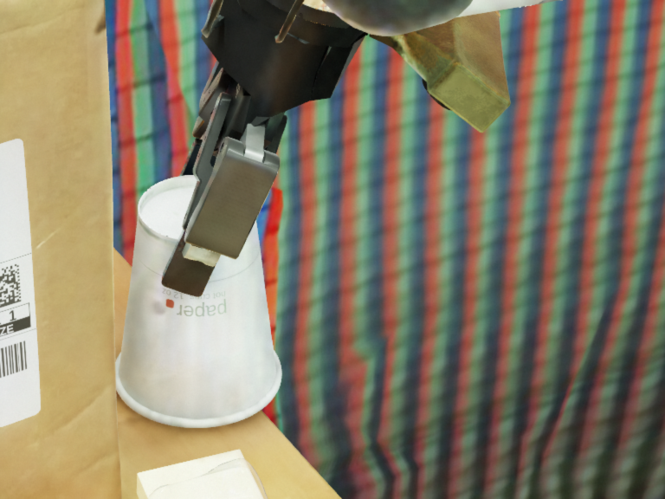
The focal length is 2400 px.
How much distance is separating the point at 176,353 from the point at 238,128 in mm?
141

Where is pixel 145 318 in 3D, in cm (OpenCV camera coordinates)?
(-9.4, 3.5, 121.3)

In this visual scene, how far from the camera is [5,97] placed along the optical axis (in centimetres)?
100.3

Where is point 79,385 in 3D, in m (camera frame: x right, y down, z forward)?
(-0.117, 0.063, 1.110)

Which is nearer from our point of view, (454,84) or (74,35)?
(74,35)

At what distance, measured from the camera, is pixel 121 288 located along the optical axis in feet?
4.361

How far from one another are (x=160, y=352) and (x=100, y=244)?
153mm

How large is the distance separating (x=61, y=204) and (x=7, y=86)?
70mm

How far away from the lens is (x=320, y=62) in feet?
3.677

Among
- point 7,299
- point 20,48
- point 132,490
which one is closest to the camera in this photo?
point 20,48

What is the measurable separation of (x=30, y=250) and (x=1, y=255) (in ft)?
0.046

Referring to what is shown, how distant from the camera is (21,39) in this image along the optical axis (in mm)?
992

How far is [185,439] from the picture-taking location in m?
1.223

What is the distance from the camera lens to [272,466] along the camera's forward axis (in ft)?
3.961

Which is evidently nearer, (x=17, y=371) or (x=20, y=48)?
(x=20, y=48)

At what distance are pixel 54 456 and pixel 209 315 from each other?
4.72 inches

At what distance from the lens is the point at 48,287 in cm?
106.7

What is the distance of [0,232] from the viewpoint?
103.7 cm

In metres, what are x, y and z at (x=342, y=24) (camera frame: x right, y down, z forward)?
(0.005, -0.104, 1.107)

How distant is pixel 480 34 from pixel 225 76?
128 millimetres

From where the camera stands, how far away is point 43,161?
40.58 inches

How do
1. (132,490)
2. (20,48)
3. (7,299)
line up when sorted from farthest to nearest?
(132,490) > (7,299) > (20,48)

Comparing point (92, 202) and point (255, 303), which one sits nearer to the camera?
point (92, 202)
